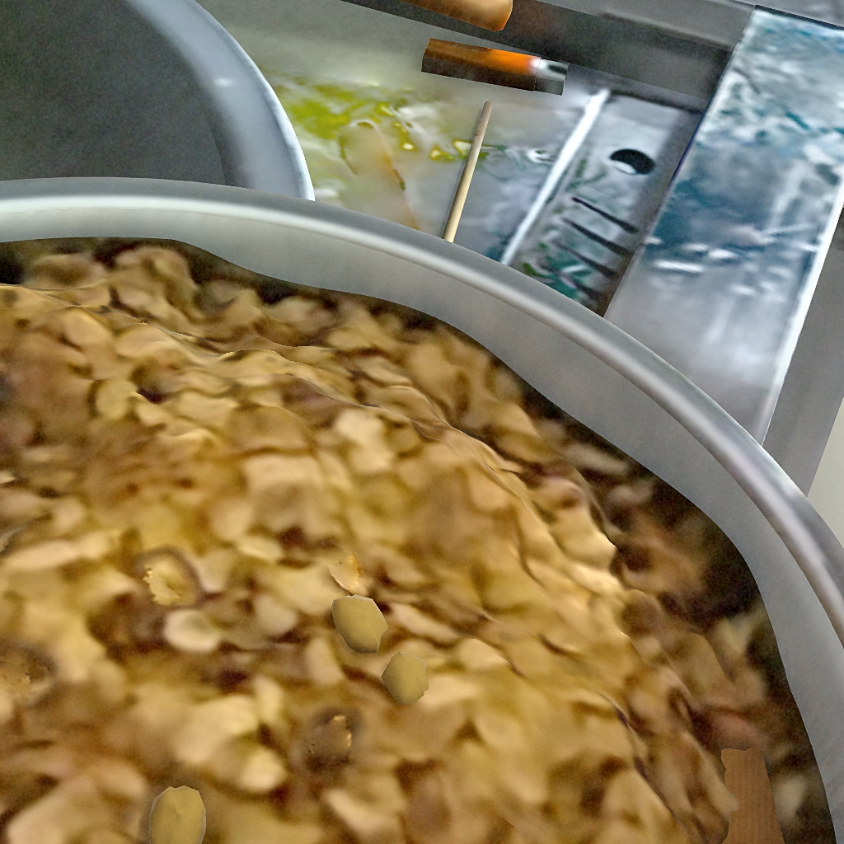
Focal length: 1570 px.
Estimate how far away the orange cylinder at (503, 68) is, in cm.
87.7
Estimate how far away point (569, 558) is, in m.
0.42
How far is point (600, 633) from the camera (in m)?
0.40
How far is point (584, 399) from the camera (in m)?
0.46
